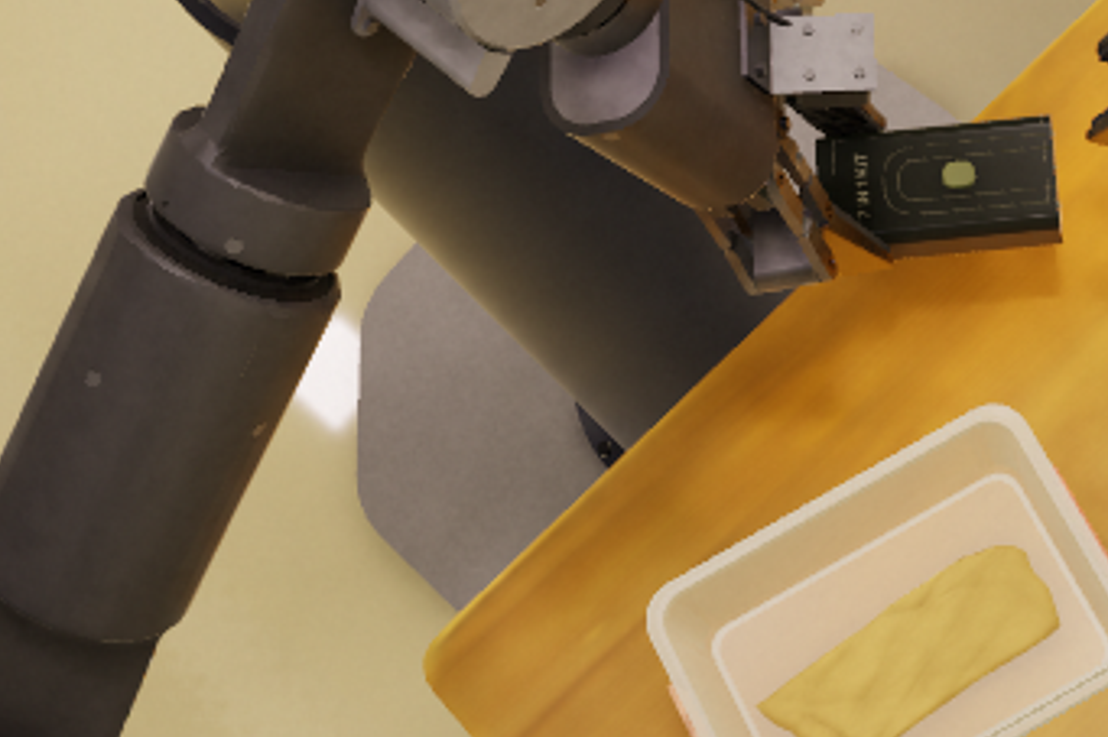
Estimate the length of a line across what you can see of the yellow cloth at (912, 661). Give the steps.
Real span ≈ 4.0 cm
Opposite edges: (878, 613), (943, 704)
Apparent span = √((943 − 878)² + (704 − 613)²) = 112 px
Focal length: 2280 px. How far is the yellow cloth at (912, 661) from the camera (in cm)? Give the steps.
Distance from the camera = focal length × real span / apparent span = 2280 × 4.0 / 112 = 81.4 cm
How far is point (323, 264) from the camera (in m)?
0.559
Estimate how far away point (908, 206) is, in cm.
84.6
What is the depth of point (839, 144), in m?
0.860
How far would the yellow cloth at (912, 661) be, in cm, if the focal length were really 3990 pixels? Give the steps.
Distance from the camera = focal length × real span / apparent span = 3990 × 4.0 / 112 = 142.5 cm
